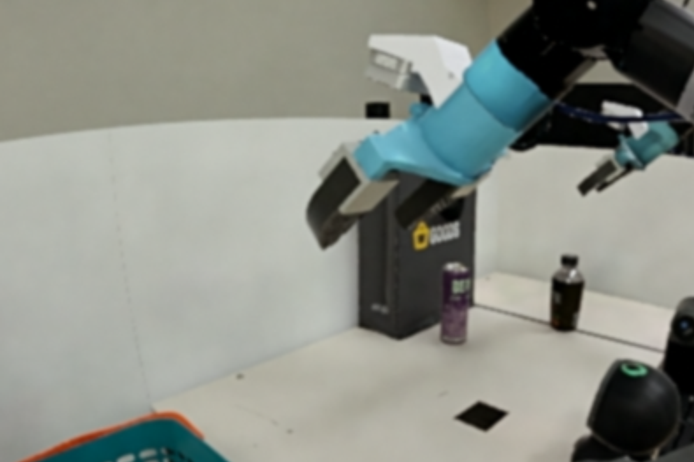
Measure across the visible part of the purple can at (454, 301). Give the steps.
Physical size ≈ 16.1 cm
Edge pixels: (453, 345), (456, 263)
Size in pixels = √((456 - 453)² + (345 - 263)²) = 82 px
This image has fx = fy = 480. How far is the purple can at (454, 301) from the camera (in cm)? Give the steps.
Depth = focal length · physical size / size in pixels = 480 · 16.1 / 82 = 94.2 cm
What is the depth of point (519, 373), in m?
0.813
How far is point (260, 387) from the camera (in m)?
0.805
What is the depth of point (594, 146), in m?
1.395
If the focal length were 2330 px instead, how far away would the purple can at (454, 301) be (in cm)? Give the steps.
Depth = focal length · physical size / size in pixels = 2330 · 16.1 / 82 = 457.5 cm
